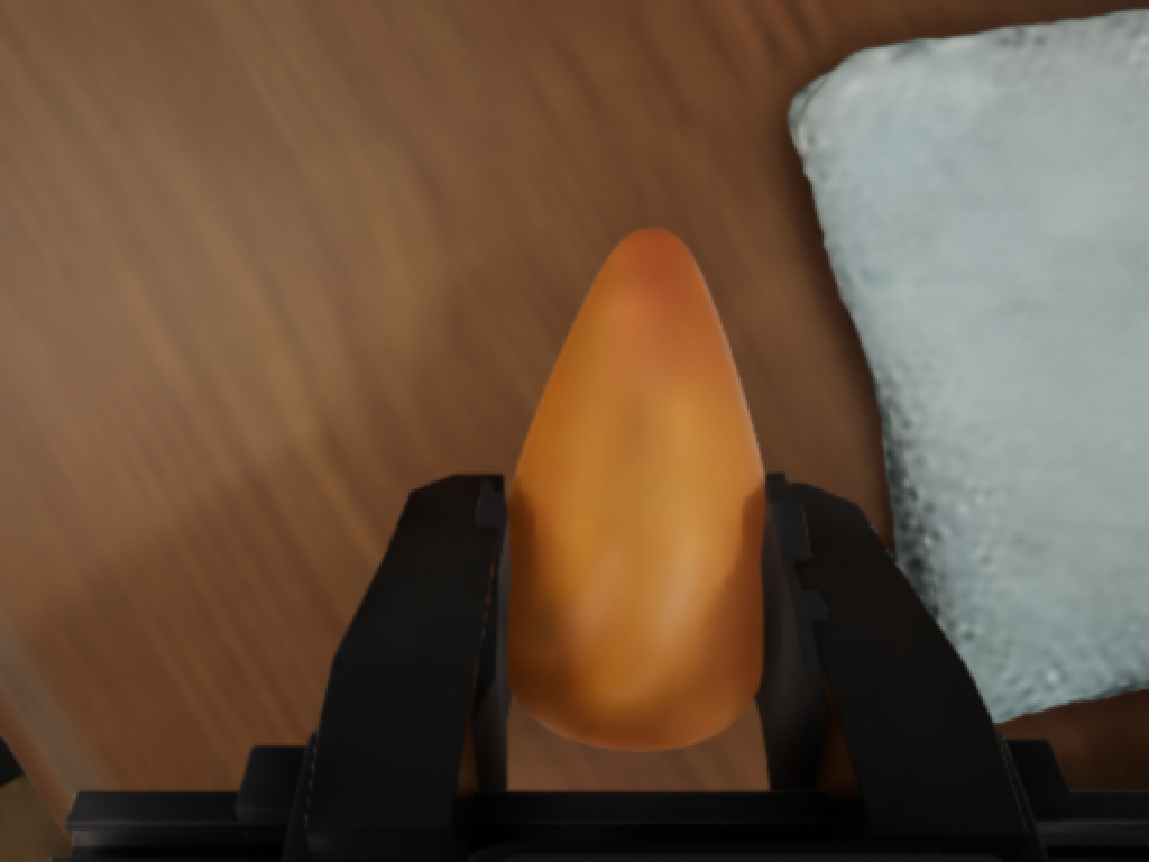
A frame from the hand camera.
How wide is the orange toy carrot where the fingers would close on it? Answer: Approximately 2.7 centimeters
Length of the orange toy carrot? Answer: Approximately 5.6 centimeters
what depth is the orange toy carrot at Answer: Approximately 10.9 centimeters
